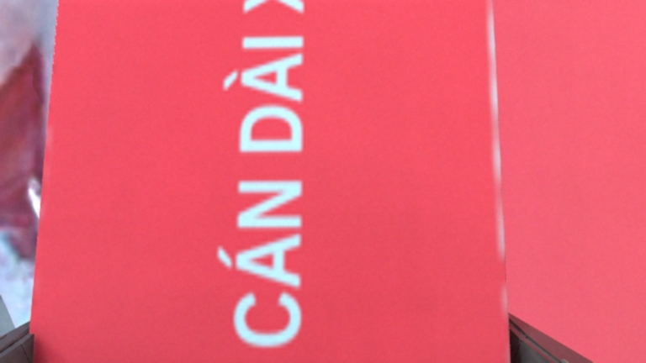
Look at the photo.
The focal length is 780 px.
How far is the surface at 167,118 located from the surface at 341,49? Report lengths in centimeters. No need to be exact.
3 cm
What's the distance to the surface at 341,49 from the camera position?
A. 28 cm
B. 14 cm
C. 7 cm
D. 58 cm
B.
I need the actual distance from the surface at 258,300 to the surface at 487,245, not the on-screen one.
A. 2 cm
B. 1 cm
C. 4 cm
C.
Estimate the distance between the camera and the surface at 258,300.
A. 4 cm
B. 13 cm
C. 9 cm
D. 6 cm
B.
